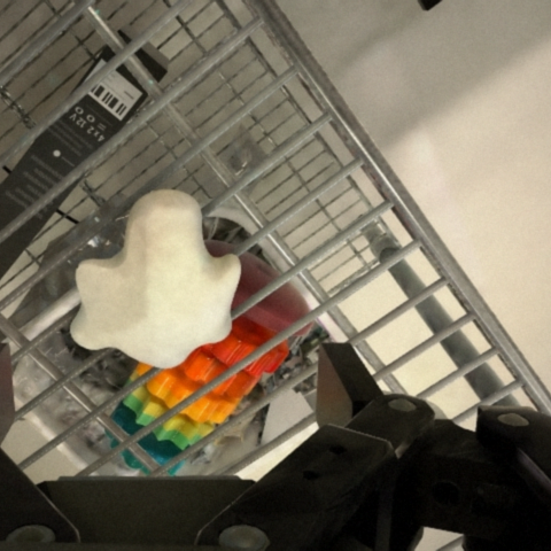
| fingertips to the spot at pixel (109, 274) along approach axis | 0.06 m |
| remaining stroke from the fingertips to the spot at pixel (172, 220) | 0.05 m |
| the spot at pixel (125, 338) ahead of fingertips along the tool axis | 0.06 m |
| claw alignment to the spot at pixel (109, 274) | Left by 0.02 m, then up by 0.01 m |
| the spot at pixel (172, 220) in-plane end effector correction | Right by 0.00 m, then up by 0.03 m |
